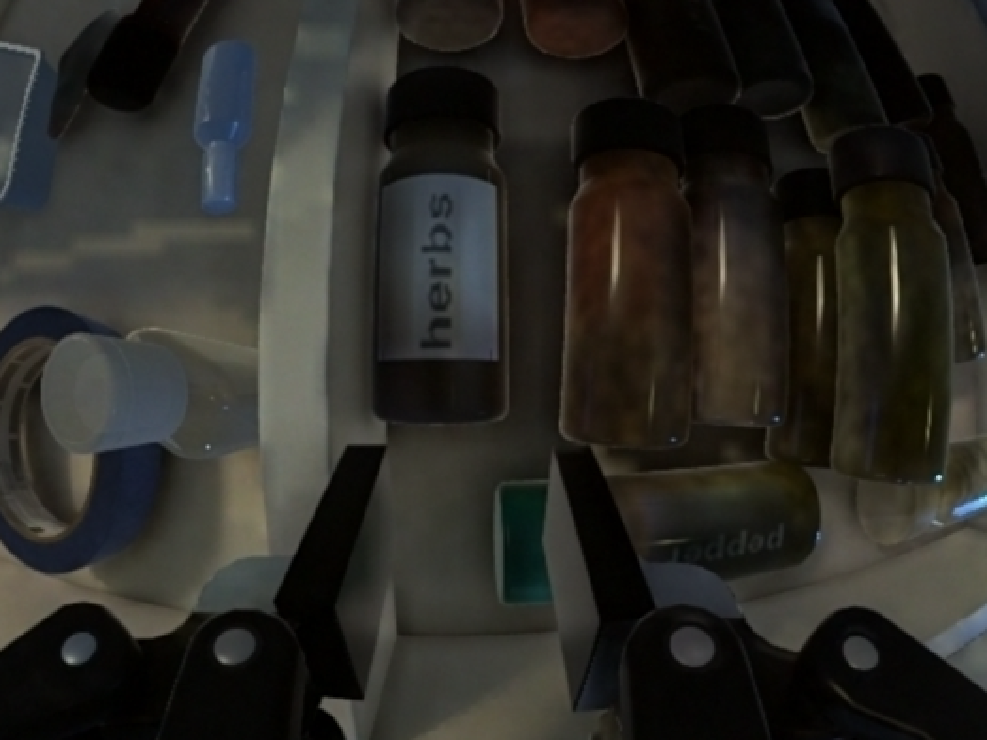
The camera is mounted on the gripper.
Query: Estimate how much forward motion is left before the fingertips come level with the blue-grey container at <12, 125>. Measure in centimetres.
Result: 9.9 centimetres
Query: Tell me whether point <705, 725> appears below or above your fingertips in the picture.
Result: Below
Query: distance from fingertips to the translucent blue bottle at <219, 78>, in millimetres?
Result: 178 millimetres
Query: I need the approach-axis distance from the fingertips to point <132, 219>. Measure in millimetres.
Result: 110 millimetres
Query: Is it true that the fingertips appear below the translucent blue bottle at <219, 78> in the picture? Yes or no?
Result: Yes
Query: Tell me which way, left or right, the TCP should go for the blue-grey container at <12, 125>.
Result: Left
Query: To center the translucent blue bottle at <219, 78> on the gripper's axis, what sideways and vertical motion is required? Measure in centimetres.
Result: 9.9 centimetres to the left, then 10.4 centimetres up
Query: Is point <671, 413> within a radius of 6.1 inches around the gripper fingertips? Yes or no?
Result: Yes
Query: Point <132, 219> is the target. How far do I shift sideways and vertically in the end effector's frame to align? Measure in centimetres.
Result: 15.1 centimetres to the left, then 5.2 centimetres up
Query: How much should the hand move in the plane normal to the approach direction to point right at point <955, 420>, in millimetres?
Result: 278 millimetres to the right, then 40 millimetres down
